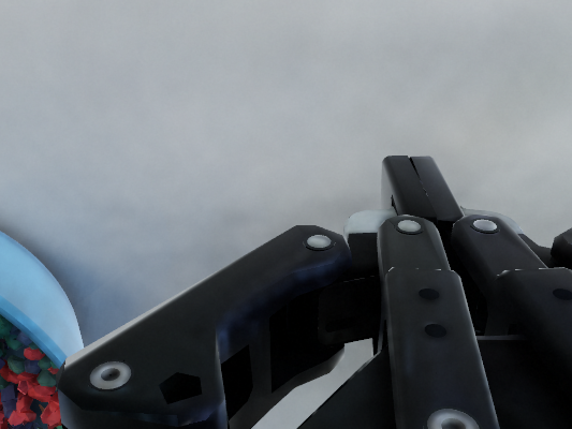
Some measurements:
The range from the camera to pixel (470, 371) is 3.2 inches.
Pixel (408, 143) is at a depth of 9.1 inches.
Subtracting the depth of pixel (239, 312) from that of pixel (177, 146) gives 5.1 inches.
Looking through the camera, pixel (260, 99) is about 8.8 inches away.
